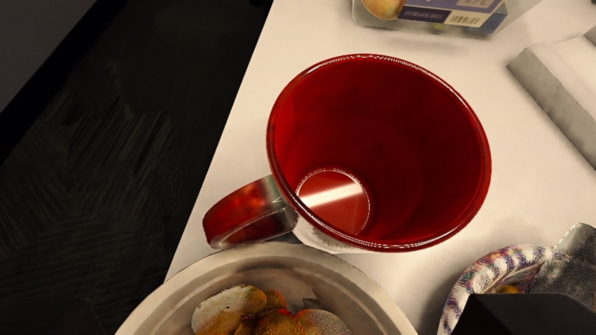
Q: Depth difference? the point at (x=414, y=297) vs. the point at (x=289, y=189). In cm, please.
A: 8.9 centimetres
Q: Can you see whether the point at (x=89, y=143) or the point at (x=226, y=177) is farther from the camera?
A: the point at (x=89, y=143)
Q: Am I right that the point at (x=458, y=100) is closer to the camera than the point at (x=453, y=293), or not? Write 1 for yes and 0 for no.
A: 1
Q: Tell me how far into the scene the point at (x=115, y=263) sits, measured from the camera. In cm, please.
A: 87.7 centimetres
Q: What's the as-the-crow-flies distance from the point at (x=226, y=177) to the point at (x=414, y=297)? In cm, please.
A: 16.1 centimetres
